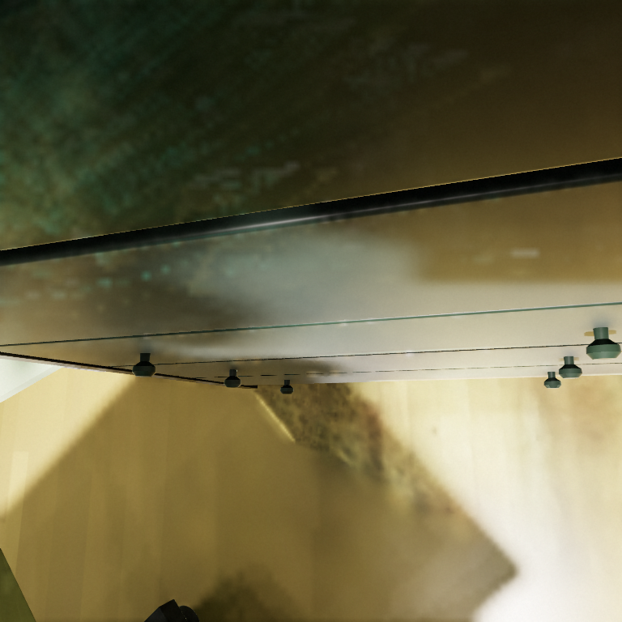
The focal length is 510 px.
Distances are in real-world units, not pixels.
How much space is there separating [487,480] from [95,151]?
1044 mm

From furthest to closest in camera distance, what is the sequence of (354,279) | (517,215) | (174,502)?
(174,502) > (354,279) > (517,215)

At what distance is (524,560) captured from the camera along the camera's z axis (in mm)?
974

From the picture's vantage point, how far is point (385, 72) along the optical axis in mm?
113

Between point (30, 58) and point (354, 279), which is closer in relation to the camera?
point (30, 58)

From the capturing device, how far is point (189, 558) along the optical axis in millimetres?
1205

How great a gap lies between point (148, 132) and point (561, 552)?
3.575 ft

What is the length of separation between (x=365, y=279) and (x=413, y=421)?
0.868 m

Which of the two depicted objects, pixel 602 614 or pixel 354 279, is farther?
pixel 602 614

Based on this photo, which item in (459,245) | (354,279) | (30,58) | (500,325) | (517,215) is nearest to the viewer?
(30,58)

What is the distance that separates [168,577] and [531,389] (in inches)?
36.86

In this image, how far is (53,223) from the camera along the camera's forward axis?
0.653 feet

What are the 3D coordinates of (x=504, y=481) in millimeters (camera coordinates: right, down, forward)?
(385, 339, 1011)

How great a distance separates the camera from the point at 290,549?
1129 mm

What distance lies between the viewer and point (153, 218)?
0.635 feet

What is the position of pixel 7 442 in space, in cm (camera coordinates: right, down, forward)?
(-87.1, 37.8, 146.2)

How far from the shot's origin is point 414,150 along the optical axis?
5.71 inches

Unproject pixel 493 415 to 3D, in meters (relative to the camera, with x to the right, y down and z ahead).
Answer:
(0.374, 0.213, 1.042)

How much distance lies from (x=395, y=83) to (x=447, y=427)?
40.61 inches

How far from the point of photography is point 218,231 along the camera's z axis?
21.7 cm

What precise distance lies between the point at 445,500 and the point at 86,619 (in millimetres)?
941

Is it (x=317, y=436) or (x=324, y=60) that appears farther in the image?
(x=317, y=436)

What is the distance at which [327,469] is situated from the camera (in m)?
1.136
